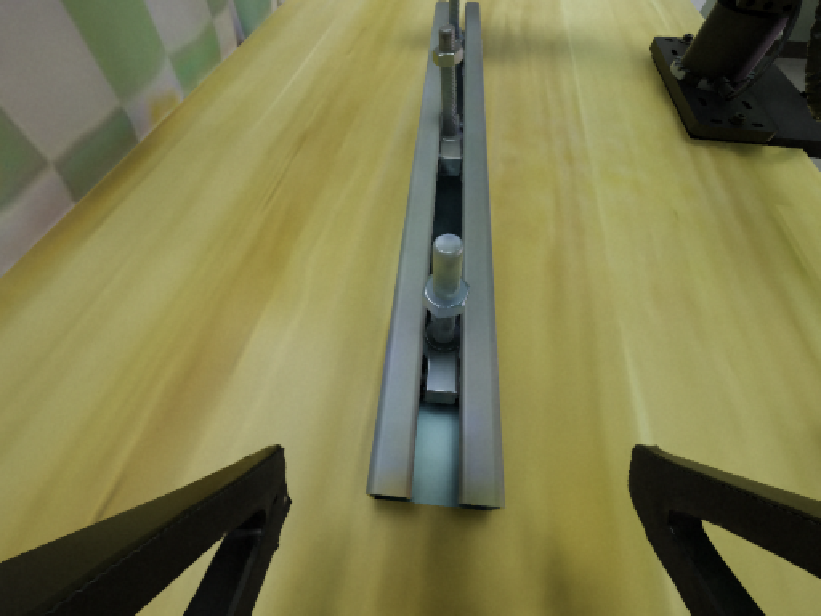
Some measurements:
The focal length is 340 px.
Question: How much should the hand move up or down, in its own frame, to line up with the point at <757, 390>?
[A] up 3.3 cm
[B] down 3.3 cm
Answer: [B] down 3.3 cm

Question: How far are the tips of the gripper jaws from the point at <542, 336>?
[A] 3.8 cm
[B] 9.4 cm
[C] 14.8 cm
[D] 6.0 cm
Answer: [C] 14.8 cm

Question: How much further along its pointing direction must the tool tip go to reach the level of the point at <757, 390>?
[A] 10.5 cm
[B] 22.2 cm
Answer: [A] 10.5 cm

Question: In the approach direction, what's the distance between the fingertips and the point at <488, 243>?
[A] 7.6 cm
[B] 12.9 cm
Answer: [B] 12.9 cm

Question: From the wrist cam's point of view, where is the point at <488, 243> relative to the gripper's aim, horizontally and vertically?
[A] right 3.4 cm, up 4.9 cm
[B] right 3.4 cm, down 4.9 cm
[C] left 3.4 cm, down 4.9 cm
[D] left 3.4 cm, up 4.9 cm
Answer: [A] right 3.4 cm, up 4.9 cm

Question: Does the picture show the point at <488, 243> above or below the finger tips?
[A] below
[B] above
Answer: [B] above

